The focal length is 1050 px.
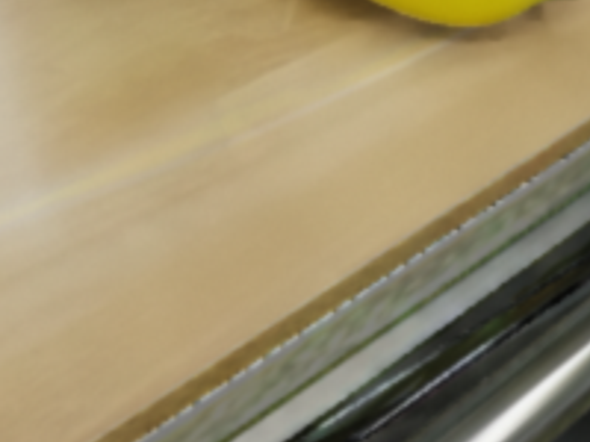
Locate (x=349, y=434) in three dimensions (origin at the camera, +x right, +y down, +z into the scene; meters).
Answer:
(0.019, 0.076, 0.385)

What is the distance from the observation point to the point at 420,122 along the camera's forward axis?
1.126 feet

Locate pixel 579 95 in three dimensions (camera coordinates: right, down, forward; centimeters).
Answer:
(9.8, -4.4, 36.1)

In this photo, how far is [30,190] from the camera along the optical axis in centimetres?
30.7

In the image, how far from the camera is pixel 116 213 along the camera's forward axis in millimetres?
307

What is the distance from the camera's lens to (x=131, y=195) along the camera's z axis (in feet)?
1.020

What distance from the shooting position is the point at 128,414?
10.79 inches

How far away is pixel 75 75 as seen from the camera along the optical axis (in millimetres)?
334

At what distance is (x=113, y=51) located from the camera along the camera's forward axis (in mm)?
341

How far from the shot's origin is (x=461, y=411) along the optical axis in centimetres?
31.5

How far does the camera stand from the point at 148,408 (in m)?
0.277
